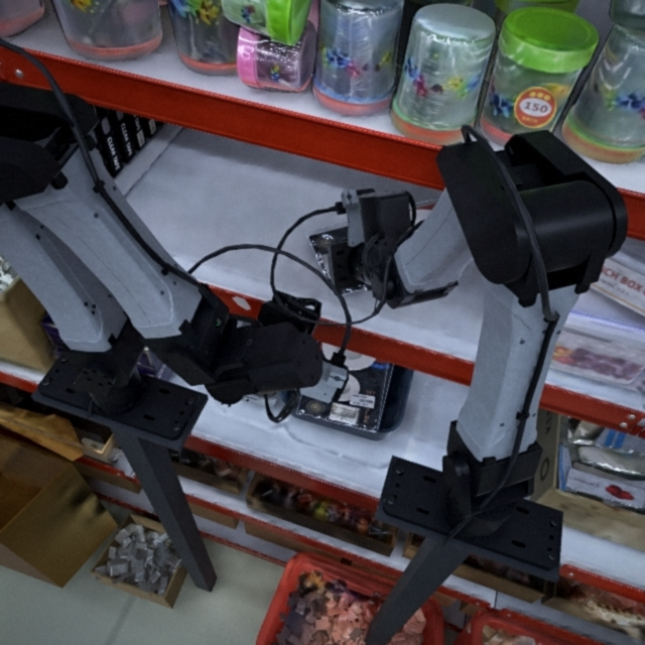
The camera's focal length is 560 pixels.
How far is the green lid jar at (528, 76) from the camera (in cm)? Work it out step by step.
Physical span ≈ 8.1 cm
Endpoints: (491, 69), (576, 87)
Apparent span = sqrt((576 - 491)^2 + (87 - 69)^2) = 87 px
Depth = focal length * physical span / apparent span = 560 * 8.1 / 87 = 52.1 cm
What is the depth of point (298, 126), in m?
0.572
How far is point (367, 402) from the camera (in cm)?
102.9
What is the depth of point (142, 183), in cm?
100.3
